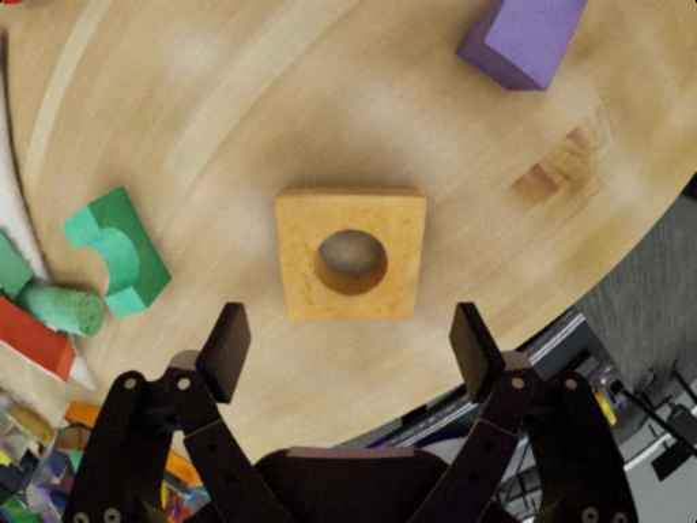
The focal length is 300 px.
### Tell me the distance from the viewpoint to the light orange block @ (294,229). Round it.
Looking through the camera, the light orange block @ (294,229) is about 15cm away.

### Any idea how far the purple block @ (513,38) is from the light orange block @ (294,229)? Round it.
A straight line from the purple block @ (513,38) to the light orange block @ (294,229) would be 14cm long.

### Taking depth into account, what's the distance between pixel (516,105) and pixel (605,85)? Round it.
The Euclidean distance from pixel (516,105) to pixel (605,85) measures 8cm.

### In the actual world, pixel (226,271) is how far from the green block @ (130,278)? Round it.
Taking depth into account, pixel (226,271) and the green block @ (130,278) are 7cm apart.

